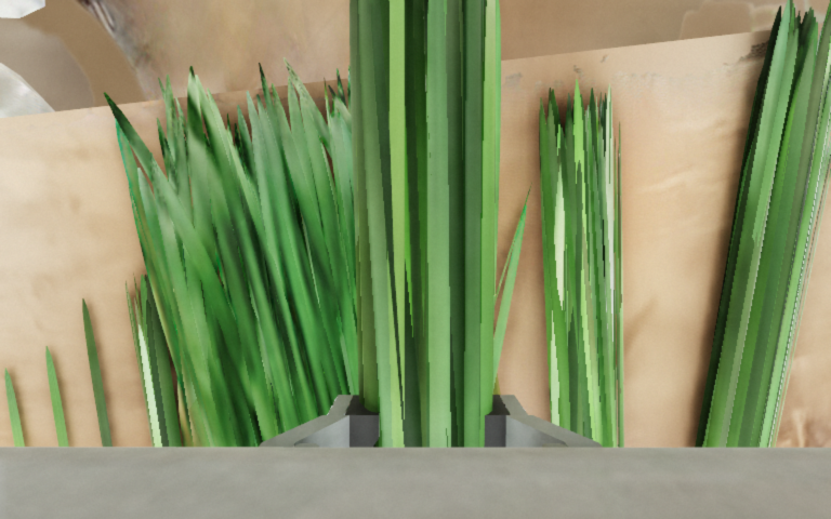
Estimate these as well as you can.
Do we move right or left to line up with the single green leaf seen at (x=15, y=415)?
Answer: Left
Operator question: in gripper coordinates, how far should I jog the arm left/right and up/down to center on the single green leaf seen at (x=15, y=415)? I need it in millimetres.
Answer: 232 mm left / 41 mm down
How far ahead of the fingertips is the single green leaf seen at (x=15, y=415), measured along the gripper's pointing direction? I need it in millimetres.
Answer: 87 mm
